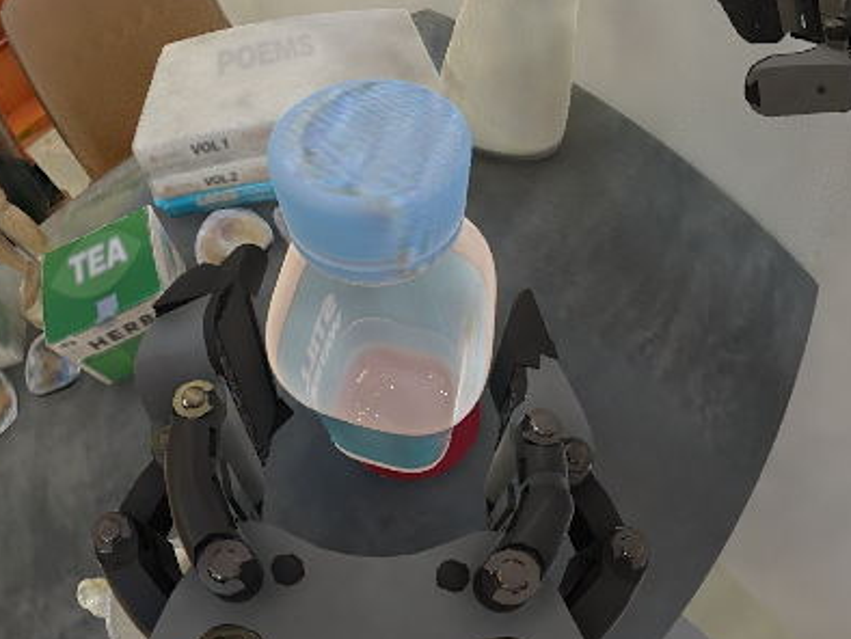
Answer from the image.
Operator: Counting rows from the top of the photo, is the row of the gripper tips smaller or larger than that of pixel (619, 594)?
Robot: smaller
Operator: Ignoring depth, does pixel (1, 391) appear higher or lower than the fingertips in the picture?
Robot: lower
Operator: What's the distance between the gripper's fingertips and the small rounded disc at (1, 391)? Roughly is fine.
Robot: 34 centimeters
